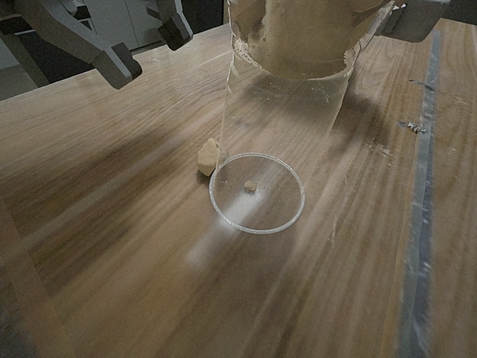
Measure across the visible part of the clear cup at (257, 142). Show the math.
Actual size ≈ 6.4 cm
Edge pixels: (219, 136), (321, 153)
Apparent size = √((321 - 219)² + (153 - 136)²) = 103 px
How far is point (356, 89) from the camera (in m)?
0.338
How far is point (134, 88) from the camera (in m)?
0.290
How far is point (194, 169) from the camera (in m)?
0.206
